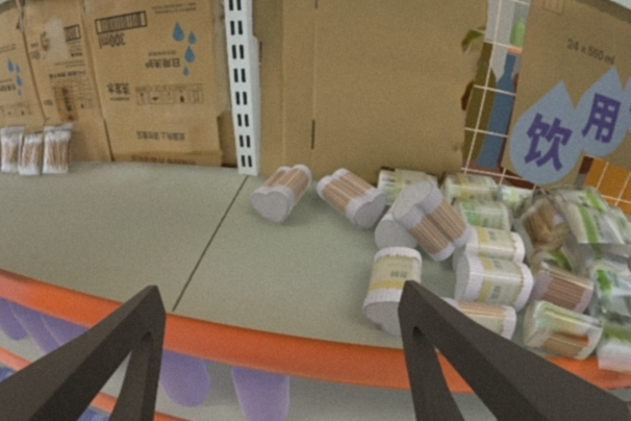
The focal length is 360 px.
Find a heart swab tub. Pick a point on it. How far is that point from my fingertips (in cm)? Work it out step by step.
Where the fingertips would meet: pixel (281, 299), depth ≈ 11.0 cm
Heart swab tub: pixel (295, 177), depth ≈ 44.6 cm
Forward = object depth - fingertip depth = 44.6 - 11.0 = 33.6 cm
Right of the fingertips ≈ 1.0 cm
Down from the fingertips ≈ -9.1 cm
Total distance = √(forward² + right² + down²) = √(33.6² + 1.0² + (-9.1)²) = 34.8 cm
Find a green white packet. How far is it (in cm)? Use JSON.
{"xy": [576, 203], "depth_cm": 32.9}
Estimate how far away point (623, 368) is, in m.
0.244
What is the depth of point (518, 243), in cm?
34.7
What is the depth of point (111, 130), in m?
0.559
